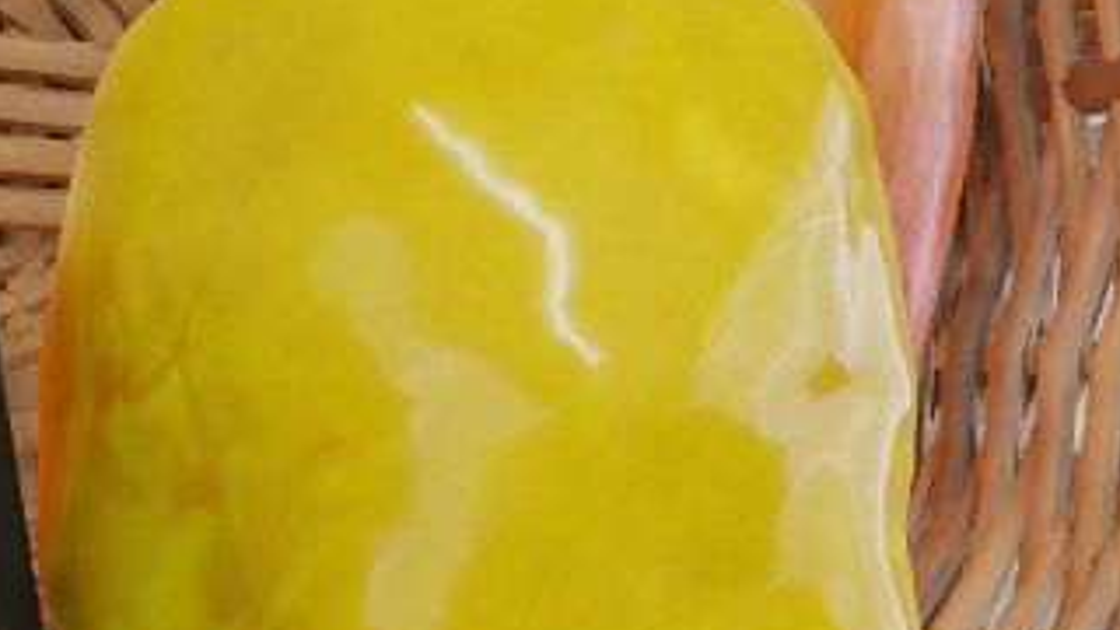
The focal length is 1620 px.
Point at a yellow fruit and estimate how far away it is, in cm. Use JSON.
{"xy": [498, 558], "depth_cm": 7.2}
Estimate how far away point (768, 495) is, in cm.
7.7
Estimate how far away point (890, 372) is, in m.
0.09
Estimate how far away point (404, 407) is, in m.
0.07
